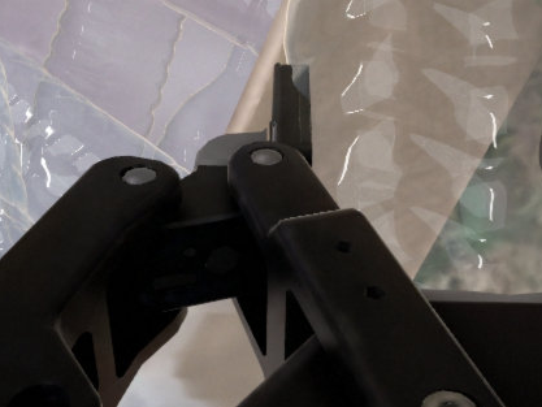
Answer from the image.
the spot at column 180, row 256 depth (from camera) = 12 cm
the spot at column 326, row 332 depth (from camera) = 9 cm
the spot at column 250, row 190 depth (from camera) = 11 cm
